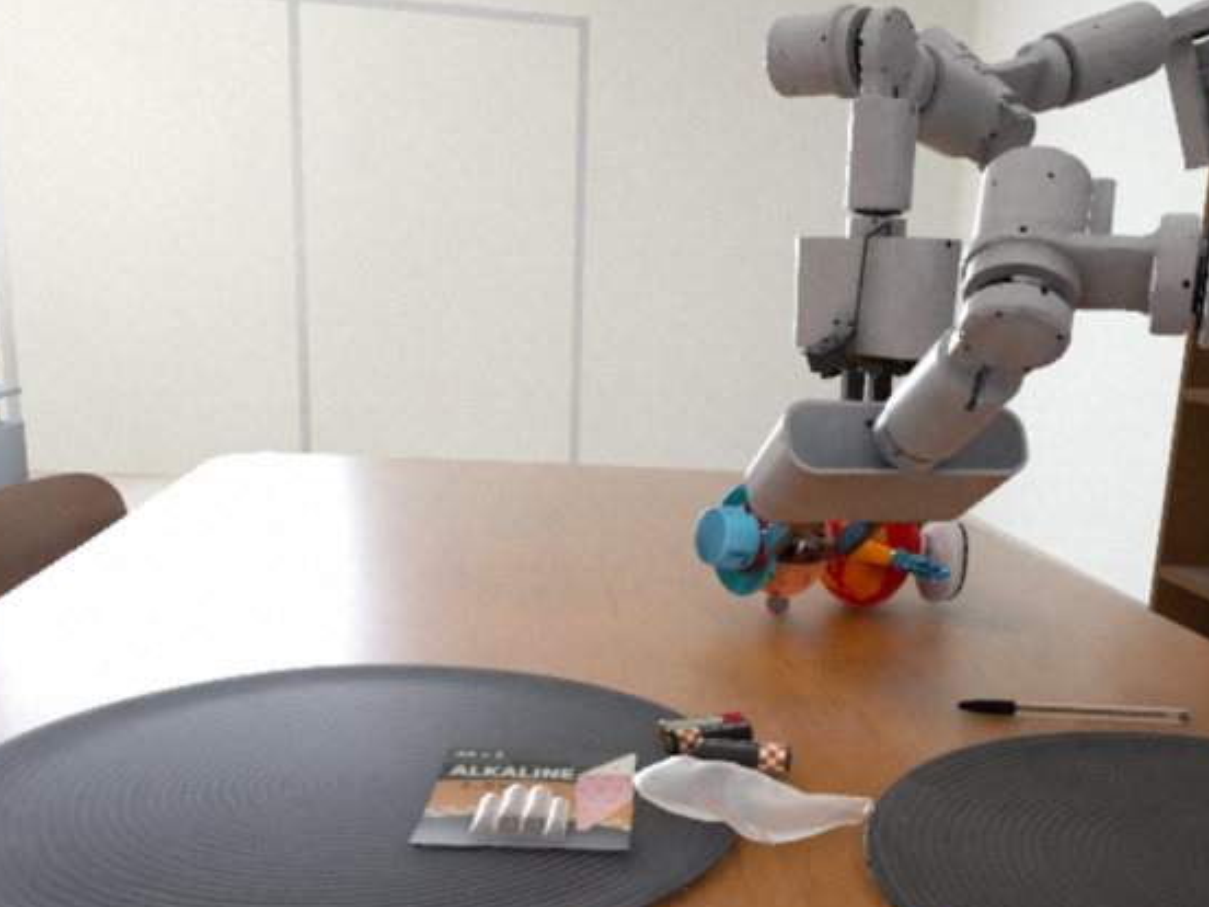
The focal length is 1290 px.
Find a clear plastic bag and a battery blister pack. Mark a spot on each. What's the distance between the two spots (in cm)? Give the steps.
Clear plastic bag: pixel (666, 783), depth ≈ 64.0 cm
Battery blister pack: pixel (572, 785), depth ≈ 64.5 cm
Gap in the image plane ≈ 4.8 cm
Depth gap = 64.5 - 64.0 = 0.5 cm
Straight-line distance = sqrt(gap in the image plane^2 + depth gap^2) = sqrt(4.8^2 + 0.5^2) = 4.8 cm
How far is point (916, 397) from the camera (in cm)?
72.6
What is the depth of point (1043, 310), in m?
0.641
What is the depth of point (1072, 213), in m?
0.666
